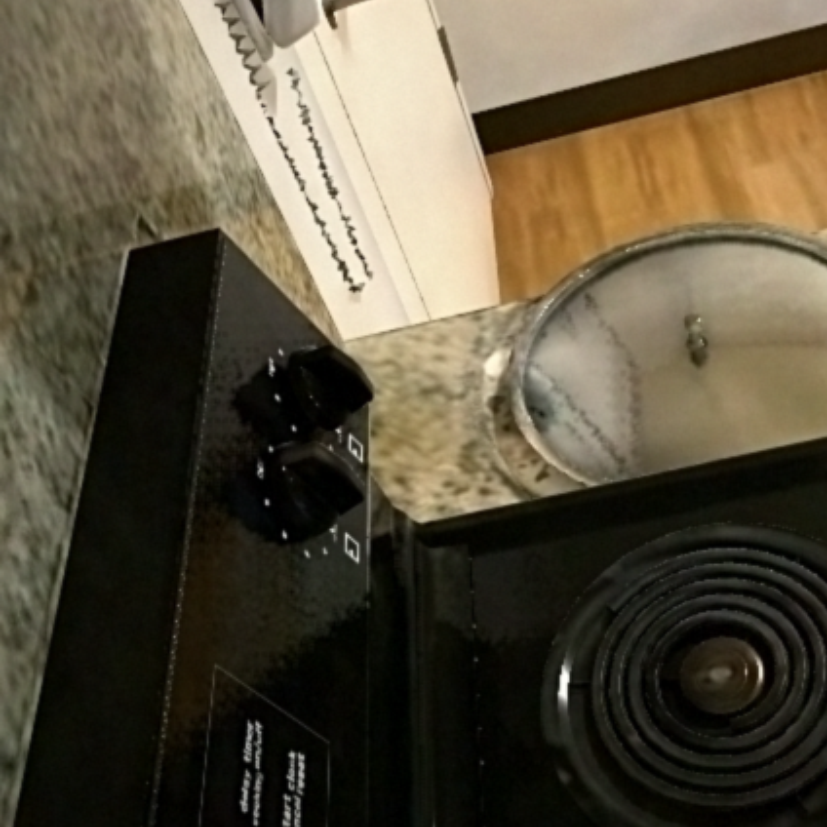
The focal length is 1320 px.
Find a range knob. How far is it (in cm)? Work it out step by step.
Pixel: (320, 502)
Opposite edges: (278, 444), (340, 516)
Apparent size = sqrt((340 - 278)^2 + (516 - 444)^2) = 95 px
True size ≈ 4.9 cm
Distance = focal length * true size / apparent size = 1320 * 4.9 / 95 = 68.1 cm
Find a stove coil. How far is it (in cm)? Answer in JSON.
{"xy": [736, 800], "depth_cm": 71.3}
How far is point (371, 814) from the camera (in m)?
0.703
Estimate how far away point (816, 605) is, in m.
0.779
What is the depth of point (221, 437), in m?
0.622
